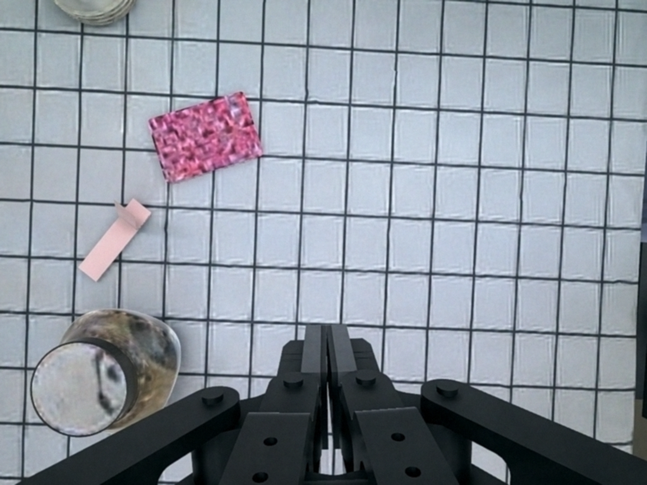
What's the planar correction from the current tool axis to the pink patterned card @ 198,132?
10.2 centimeters left, then 8.5 centimeters up
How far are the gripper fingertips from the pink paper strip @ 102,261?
30.1 centimeters
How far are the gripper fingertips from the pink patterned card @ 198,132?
29.0 centimeters
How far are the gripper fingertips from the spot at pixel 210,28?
33.7 centimeters
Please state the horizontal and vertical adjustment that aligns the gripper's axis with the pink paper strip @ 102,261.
18.2 centimeters left, then 2.1 centimeters down
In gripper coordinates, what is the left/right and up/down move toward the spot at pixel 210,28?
9.1 centimeters left, then 17.2 centimeters up
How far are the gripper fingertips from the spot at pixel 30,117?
37.0 centimeters
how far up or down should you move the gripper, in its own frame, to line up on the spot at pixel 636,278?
4.0 centimeters down
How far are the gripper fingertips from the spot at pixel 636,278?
37.3 centimeters
